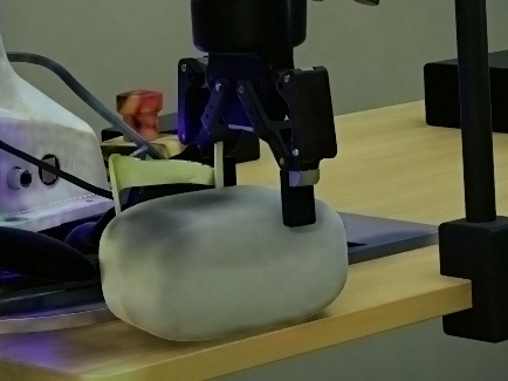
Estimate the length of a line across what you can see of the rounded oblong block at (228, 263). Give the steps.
Actual size ≈ 15.6 cm
Endpoints: (112, 195), (313, 314)
Size in pixels = √((313 − 112)² + (314 − 195)²) = 234 px
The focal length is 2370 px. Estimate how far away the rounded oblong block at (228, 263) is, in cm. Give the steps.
Distance = focal length × actual size ÷ size in pixels = 2370 × 15.6 ÷ 234 = 158.0 cm
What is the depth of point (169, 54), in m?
3.26
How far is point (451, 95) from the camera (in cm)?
238.5
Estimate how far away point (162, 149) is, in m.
1.98
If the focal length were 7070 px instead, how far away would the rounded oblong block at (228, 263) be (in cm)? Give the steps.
Distance = focal length × actual size ÷ size in pixels = 7070 × 15.6 ÷ 234 = 471.3 cm
